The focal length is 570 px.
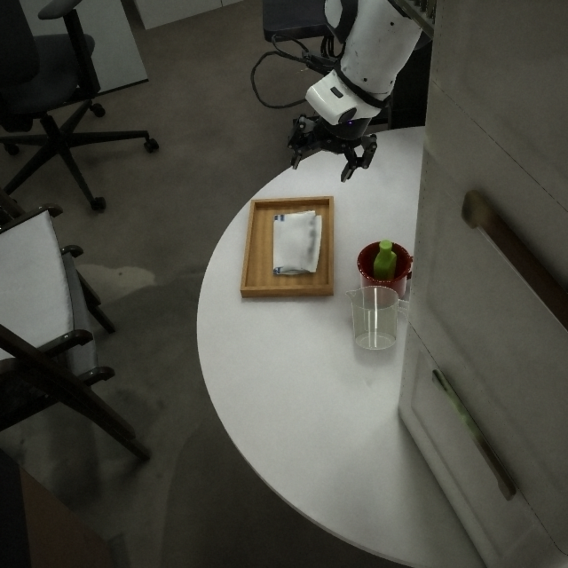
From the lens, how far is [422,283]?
59.4 centimetres

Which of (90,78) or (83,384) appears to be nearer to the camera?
(83,384)

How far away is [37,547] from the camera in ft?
3.463

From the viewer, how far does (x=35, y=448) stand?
174.4cm

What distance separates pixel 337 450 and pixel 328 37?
83.7cm

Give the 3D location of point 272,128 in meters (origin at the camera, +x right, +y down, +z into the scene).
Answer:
(-0.049, -0.688, 2.512)

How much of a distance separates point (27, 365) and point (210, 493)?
0.686m

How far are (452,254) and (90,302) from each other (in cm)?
151.0

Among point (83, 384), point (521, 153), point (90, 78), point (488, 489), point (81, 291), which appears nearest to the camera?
point (521, 153)

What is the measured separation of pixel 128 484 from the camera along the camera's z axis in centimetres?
164.4

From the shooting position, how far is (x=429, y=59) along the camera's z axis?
4.095ft

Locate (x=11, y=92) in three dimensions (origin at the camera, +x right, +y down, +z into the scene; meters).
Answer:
(-0.962, -0.674, 2.006)

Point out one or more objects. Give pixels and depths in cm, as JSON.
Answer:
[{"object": "office chair", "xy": [50, 71], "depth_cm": 205.0}, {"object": "green bottle", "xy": [384, 260], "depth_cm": 95.7}, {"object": "clear cup", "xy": [377, 319], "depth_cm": 91.8}, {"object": "white folded cloth", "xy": [303, 250], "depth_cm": 108.4}, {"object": "wooden tray", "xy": [298, 201], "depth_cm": 116.2}]

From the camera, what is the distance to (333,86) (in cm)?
82.6

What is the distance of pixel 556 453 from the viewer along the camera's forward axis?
1.506 feet

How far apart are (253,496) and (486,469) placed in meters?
1.076

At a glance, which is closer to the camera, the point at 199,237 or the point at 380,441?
the point at 380,441

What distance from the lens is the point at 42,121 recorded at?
2293 mm
